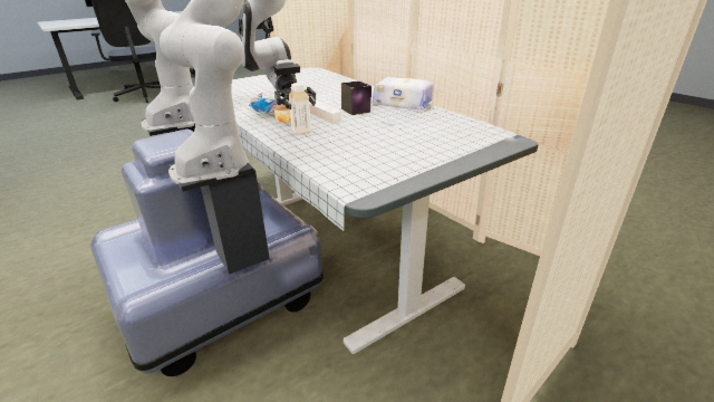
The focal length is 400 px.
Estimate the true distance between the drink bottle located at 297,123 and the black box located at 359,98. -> 1 ft.
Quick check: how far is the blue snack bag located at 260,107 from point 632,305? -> 6 ft.
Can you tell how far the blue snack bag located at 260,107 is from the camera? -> 5 ft.
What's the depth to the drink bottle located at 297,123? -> 5 ft.
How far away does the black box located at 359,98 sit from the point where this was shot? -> 5 ft.
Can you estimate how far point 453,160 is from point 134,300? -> 3 ft.
